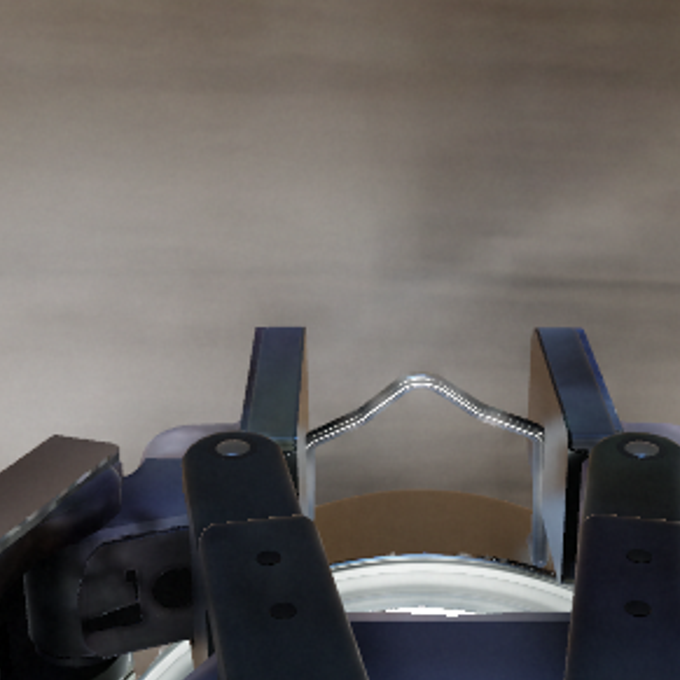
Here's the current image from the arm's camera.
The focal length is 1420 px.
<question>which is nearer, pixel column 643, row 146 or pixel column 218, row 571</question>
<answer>pixel column 218, row 571</answer>
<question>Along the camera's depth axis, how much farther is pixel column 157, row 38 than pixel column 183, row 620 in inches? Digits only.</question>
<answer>2.3</answer>
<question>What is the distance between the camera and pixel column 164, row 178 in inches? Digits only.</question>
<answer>9.2</answer>
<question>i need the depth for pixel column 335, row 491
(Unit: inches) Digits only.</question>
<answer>10.1</answer>
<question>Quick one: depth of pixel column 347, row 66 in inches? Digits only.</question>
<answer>8.9</answer>
